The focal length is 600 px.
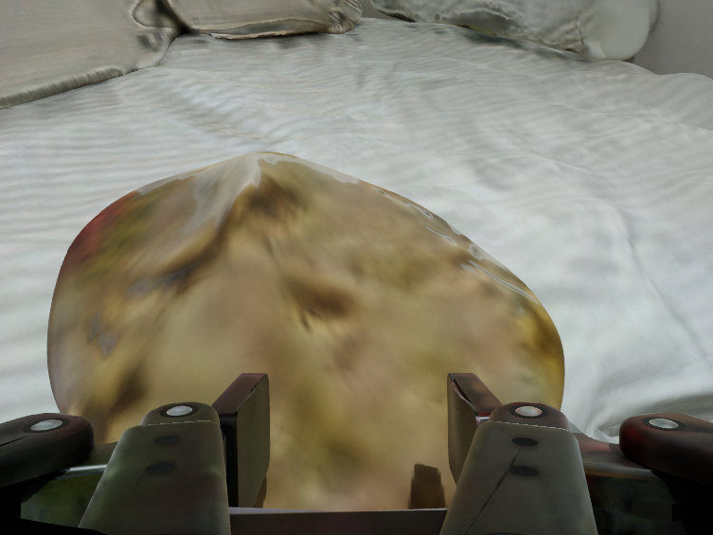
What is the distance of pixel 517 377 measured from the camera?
0.634 ft

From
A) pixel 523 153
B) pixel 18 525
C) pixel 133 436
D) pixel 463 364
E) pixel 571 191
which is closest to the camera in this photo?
pixel 18 525

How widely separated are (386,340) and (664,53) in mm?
1399

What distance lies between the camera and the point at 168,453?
0.063 metres

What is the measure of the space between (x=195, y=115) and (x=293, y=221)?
1.484 feet

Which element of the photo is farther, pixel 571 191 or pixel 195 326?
pixel 571 191

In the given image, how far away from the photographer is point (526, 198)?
0.464 meters

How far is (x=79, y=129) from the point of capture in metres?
0.537

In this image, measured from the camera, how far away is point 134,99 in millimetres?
619

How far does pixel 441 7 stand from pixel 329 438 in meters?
1.390

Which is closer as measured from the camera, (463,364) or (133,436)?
(133,436)

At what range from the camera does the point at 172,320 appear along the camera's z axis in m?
0.164

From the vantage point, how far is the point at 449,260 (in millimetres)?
223

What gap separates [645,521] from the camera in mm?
85

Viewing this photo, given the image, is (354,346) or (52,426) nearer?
(52,426)

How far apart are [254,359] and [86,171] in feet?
1.185

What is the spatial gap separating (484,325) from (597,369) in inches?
7.01

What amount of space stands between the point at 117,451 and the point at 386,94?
728 millimetres

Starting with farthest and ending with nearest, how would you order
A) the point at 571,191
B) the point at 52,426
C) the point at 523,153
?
1. the point at 523,153
2. the point at 571,191
3. the point at 52,426

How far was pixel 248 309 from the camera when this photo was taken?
163mm

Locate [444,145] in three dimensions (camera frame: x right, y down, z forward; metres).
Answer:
(0.091, -0.126, 0.608)

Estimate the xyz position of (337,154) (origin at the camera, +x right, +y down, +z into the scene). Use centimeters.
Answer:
(-1.7, -10.1, 53.1)

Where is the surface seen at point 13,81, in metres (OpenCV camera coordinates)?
(-0.334, -0.181, 0.579)
